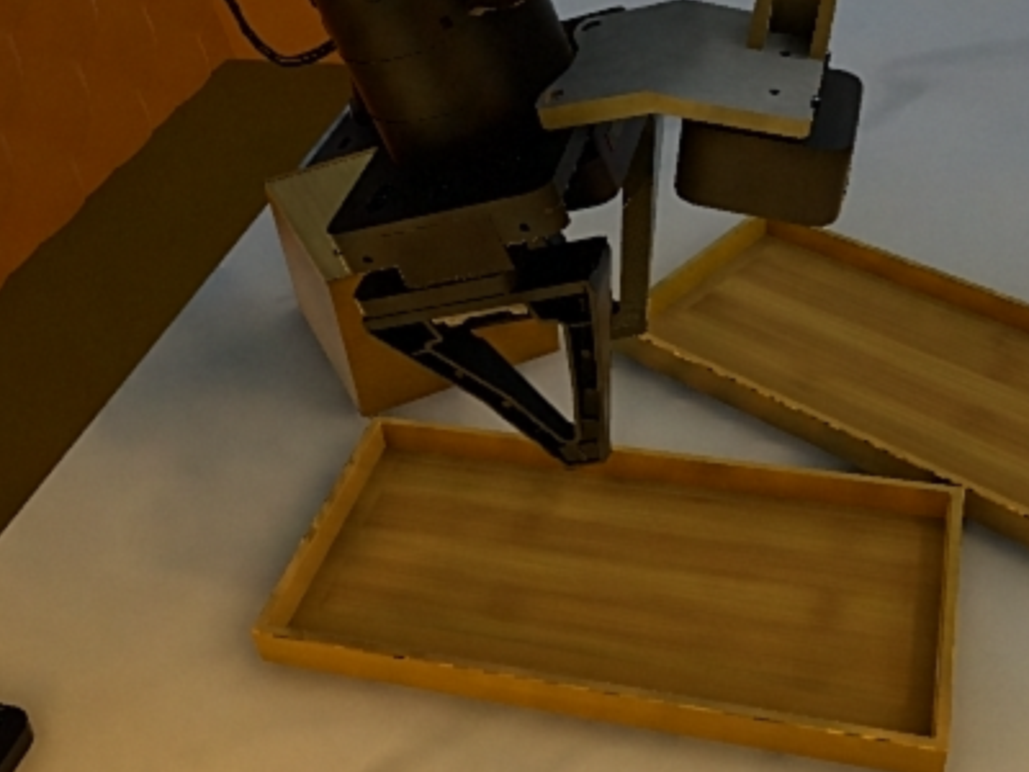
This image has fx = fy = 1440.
Q1. Compute the real length of the light wooden tray at (600, 613).
A1. About 0.281 m

Q2. Find the depth of the light wooden tray at (600, 613).
A2. About 0.603 m

